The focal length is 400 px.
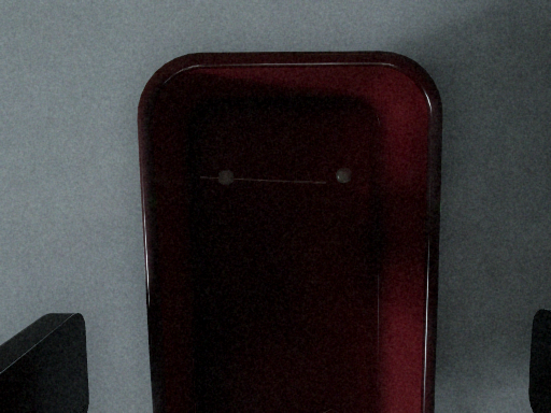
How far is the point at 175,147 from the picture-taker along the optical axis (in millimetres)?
75

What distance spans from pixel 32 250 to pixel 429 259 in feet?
0.329

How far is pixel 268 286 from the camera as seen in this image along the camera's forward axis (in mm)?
87

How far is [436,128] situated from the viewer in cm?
6.5

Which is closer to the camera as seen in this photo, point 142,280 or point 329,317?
point 329,317

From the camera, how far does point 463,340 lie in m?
0.115

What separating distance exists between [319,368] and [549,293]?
0.073 metres

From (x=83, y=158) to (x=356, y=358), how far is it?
84 millimetres

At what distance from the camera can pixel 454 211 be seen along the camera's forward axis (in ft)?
0.362

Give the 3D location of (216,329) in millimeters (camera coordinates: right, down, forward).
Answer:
(-13, 27, 87)

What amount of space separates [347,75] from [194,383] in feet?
0.223

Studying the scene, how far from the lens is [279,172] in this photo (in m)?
0.084

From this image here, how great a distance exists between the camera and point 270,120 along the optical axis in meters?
0.083

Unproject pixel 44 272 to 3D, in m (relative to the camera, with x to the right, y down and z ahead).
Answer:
(-0.063, 0.018, 0.110)

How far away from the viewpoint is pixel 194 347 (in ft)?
0.283

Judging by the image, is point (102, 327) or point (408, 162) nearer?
point (408, 162)
